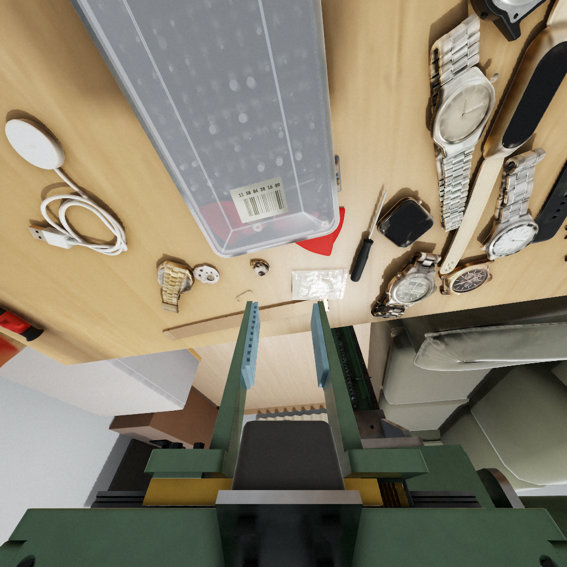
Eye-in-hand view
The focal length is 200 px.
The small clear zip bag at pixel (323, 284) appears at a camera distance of 222 mm.
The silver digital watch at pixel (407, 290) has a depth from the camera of 209 mm.
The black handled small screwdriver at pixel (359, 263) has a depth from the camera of 200 mm.
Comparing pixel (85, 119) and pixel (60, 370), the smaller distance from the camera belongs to pixel (85, 119).
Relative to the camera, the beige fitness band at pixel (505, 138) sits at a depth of 131 mm.
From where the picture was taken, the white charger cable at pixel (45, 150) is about 140 mm away.
